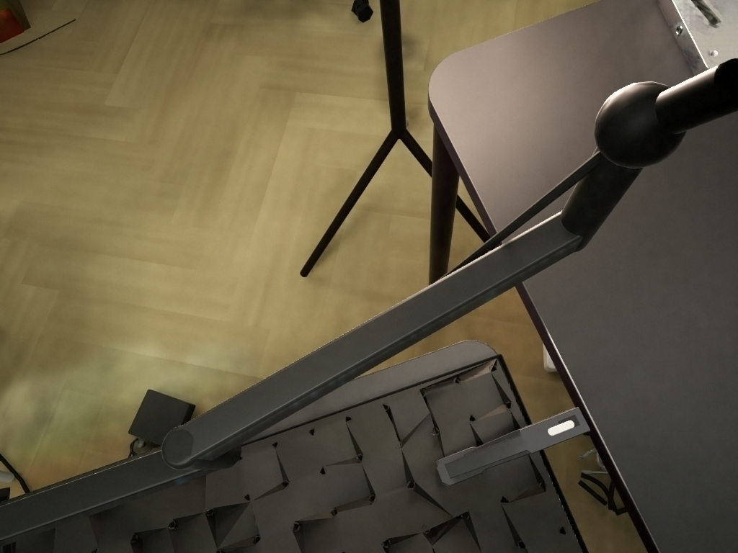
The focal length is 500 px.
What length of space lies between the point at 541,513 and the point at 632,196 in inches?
11.69

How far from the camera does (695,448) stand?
0.39 m

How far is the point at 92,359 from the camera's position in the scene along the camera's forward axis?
125.8 centimetres

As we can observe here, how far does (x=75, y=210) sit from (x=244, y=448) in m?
1.31

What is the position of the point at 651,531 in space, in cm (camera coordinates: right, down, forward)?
(21.1, 19.0, 37.3)

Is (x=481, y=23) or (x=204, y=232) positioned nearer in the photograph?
(x=204, y=232)

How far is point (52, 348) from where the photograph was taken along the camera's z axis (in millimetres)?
1280

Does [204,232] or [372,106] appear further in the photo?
[372,106]

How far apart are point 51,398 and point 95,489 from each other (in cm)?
120.3

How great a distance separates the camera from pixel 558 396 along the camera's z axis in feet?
3.66

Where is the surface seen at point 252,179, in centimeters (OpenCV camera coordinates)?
(-32.6, -27.2, 140.0)

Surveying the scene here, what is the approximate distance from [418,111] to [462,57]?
2.974 ft

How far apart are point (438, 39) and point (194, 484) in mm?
1466

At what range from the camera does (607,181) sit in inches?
7.27

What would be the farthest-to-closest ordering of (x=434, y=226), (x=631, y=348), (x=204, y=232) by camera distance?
1. (x=204, y=232)
2. (x=434, y=226)
3. (x=631, y=348)

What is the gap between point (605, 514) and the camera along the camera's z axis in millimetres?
1024

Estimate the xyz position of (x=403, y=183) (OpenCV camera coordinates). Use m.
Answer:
(0.094, -0.250, 1.346)

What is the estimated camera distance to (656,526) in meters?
0.37

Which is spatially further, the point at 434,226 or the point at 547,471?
the point at 434,226

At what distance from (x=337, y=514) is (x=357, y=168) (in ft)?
3.66

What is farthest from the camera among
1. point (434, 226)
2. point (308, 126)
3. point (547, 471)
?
point (308, 126)

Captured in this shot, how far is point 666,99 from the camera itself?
0.15 meters

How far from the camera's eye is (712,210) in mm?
457
